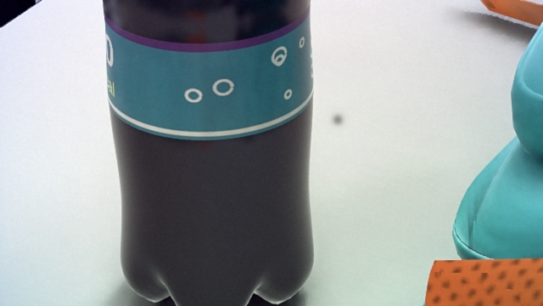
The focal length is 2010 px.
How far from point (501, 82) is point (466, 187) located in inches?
3.14

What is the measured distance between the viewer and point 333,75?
746mm

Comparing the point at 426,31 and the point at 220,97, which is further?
the point at 426,31

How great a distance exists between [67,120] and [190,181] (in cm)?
15.8

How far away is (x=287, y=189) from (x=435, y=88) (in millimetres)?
164

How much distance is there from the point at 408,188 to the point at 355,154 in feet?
0.10

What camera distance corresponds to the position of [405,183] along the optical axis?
0.67 m

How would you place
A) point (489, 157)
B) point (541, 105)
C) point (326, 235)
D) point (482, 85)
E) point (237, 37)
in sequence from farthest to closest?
1. point (482, 85)
2. point (489, 157)
3. point (326, 235)
4. point (237, 37)
5. point (541, 105)

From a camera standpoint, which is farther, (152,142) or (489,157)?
(489,157)

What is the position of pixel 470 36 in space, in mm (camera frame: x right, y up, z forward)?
(76, 45, 772)

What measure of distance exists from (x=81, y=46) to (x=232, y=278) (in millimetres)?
212

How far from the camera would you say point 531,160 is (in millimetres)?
517

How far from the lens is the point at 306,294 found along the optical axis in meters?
0.61

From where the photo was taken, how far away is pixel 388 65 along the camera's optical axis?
29.62 inches

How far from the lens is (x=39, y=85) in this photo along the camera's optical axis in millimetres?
745

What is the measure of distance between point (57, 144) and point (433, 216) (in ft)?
0.46

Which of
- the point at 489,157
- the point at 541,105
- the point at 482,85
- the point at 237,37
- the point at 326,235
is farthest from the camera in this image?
the point at 482,85

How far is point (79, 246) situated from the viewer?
0.64 m

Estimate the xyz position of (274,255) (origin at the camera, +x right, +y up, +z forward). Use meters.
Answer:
(0.001, -0.030, 0.589)

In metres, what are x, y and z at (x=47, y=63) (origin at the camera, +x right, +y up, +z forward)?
(-0.085, 0.034, 0.761)

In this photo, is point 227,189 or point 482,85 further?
point 482,85

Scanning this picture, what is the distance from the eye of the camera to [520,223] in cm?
49.1

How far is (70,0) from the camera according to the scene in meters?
0.81
